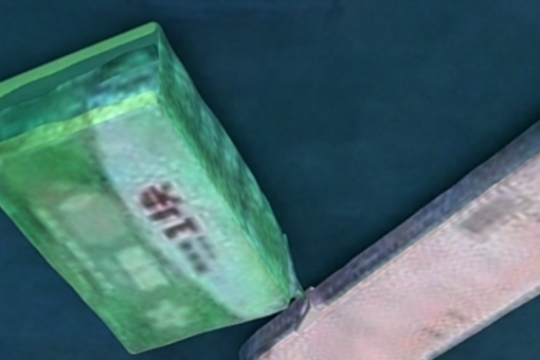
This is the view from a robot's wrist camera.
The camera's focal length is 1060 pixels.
1. So how far is the phone case package at 351,322 from the green rectangular pack at 56,165, in cm? Roughly is fine. Say it as you would aloud.
Sixteen centimetres.
2. Measured side to side, is the green rectangular pack at 56,165 larger than 3 centimetres? Answer yes or no.
Yes.
3. I want the one farther from the camera, the phone case package at 351,322 or the green rectangular pack at 56,165.
The phone case package.
